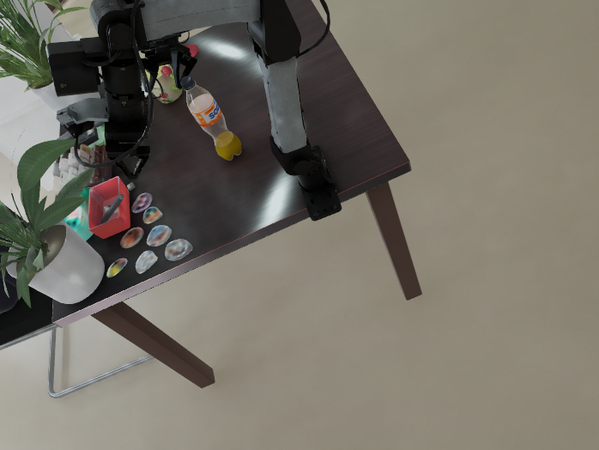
How much distance lies between the potted plant @ (x=69, y=266) and the clear soda bottle @ (x=214, y=125), point to point? Measure in cm.
approximately 44.5 centimeters
How much distance lies between the spot at pixel (x=209, y=15) and the spot at pixel (x=100, y=201), point to point? Measure in cm.
approximately 73.7 centimeters
How much distance lies between the spot at pixel (x=13, y=285) and the spot at pixel (x=108, y=197), point to point? Measure in cm.
approximately 48.8 centimeters
How much distance lies between the spot at pixel (x=19, y=245) and the spot at pixel (x=61, y=106), point to point? Measure in cm.
approximately 60.7 centimeters
Estimate the distance between the camera and the clear soda bottle @ (x=214, y=125). Measure in cm.
approximately 119.4 centimeters
Distance of the spot at pixel (x=209, y=15) from the lens? Measure in cm.
approximately 77.5 centimeters
How far away does the potted plant @ (x=69, y=266) sit from the point where this was shot? Measure in cm.
approximately 110.5 centimeters
Ranking the spot at pixel (x=19, y=245) and the spot at pixel (x=108, y=197) by distance from the camera, which comes out farther?
the spot at pixel (x=108, y=197)
